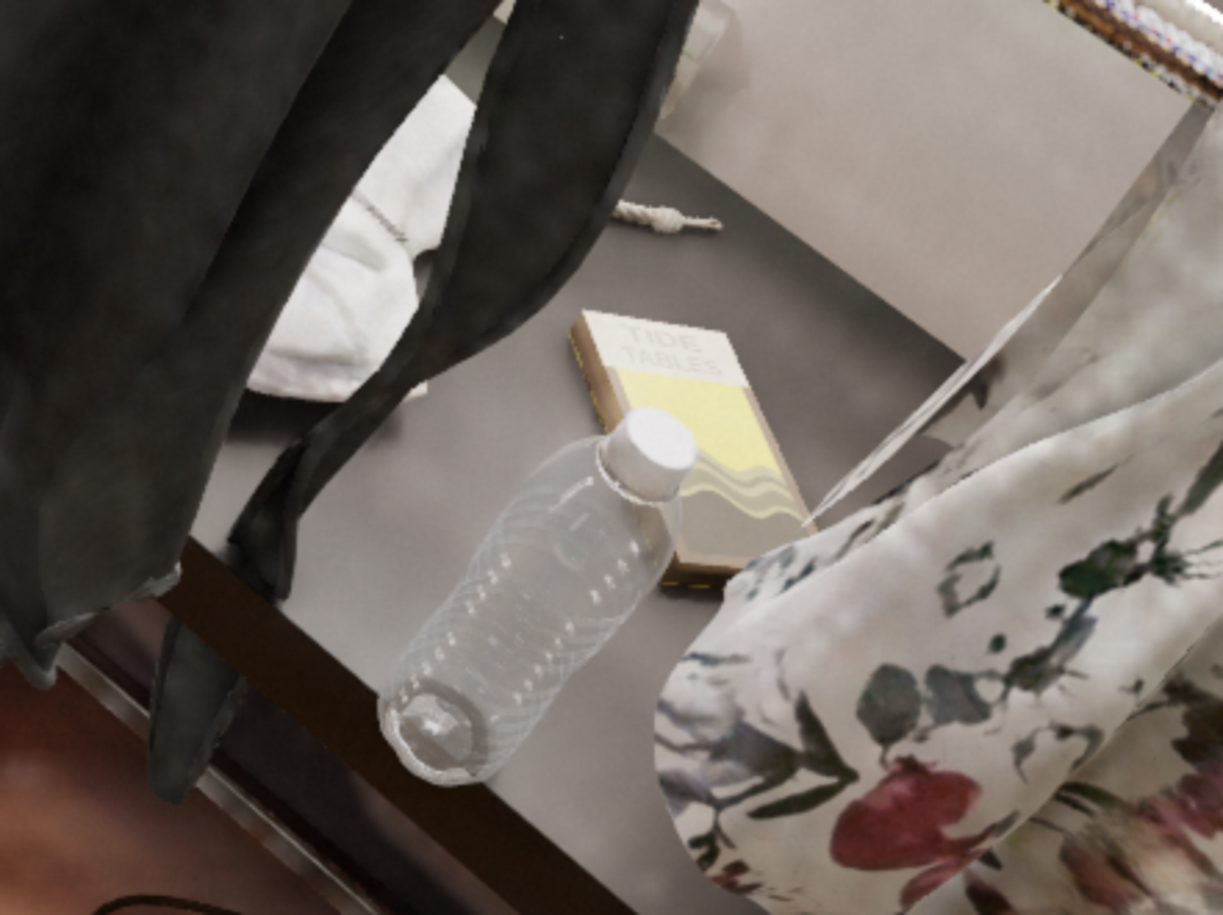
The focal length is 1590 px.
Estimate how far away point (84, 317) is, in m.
0.51
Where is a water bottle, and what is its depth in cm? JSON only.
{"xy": [522, 591], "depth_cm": 58.0}
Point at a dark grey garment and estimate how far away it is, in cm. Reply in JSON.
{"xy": [34, 173], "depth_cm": 50.9}
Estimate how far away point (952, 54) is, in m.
1.38
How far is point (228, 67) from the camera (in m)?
0.43
